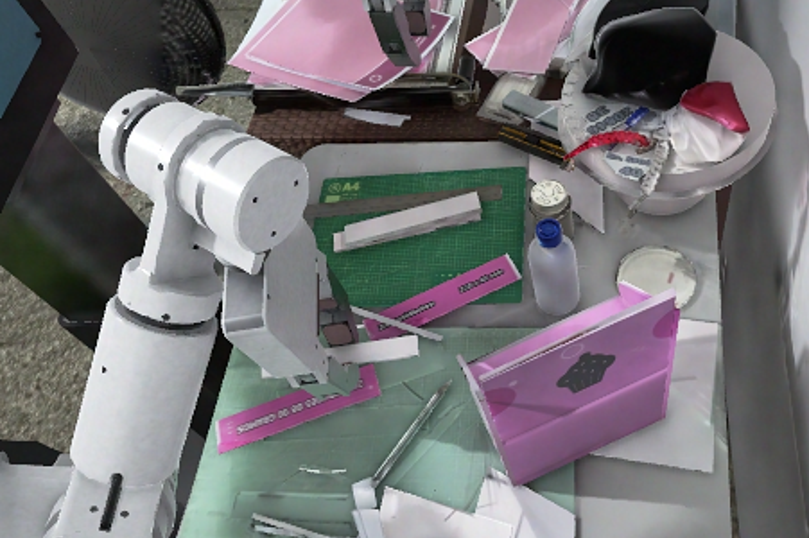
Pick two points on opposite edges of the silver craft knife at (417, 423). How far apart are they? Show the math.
Physical size ≈ 15.3 cm
Edge pixels: (371, 486), (449, 380)
Size in pixels = sqrt((449 - 371)^2 + (486 - 380)^2) = 132 px
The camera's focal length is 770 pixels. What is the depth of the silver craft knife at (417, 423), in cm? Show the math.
Distance from the camera = focal length * physical size / size in pixels = 770 * 15.3 / 132 = 89.2 cm
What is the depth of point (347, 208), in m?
1.12
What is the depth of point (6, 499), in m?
0.60
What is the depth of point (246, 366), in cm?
100.8
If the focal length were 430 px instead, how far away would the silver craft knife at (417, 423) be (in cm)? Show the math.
Distance from the camera = focal length * physical size / size in pixels = 430 * 15.3 / 132 = 49.8 cm
